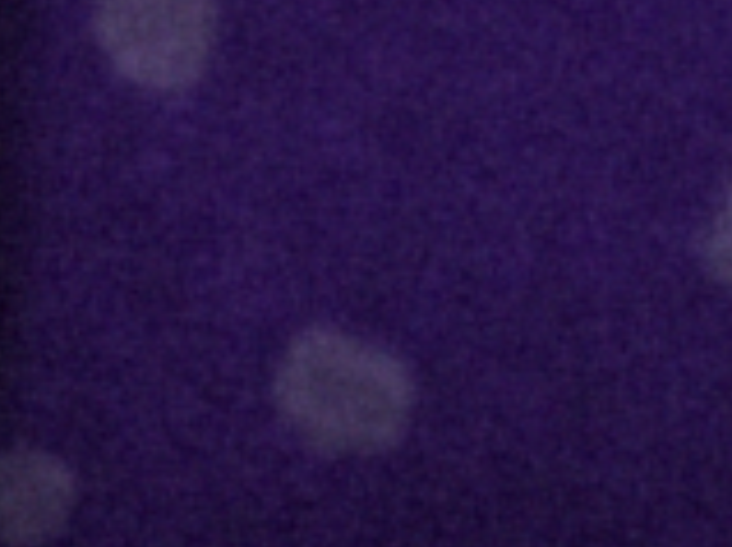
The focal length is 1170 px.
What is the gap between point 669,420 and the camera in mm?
69

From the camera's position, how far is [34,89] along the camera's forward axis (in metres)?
0.074

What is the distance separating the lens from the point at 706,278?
0.066m

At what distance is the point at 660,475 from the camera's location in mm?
70

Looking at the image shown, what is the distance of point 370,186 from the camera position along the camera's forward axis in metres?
0.070

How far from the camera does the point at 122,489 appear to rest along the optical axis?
81mm

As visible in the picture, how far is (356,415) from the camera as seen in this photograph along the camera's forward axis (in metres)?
0.074

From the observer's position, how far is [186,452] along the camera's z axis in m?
0.079

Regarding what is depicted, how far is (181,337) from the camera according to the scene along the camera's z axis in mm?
76
